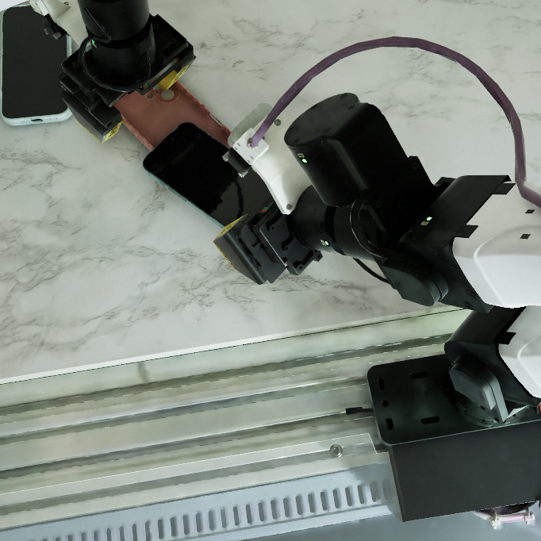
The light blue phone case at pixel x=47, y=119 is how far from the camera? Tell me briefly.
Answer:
Depth: 73.7 centimetres.
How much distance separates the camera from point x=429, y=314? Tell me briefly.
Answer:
Depth: 69.3 centimetres.
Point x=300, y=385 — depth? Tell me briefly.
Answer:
About 64.0 centimetres from the camera.
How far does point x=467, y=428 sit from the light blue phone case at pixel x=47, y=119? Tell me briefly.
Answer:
My estimate is 51.8 centimetres.
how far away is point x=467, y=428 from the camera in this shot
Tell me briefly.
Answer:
About 59.6 centimetres.
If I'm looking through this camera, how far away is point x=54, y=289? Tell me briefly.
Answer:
Its depth is about 67.3 centimetres.
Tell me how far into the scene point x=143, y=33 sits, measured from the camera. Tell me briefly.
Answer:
Depth: 60.0 centimetres.
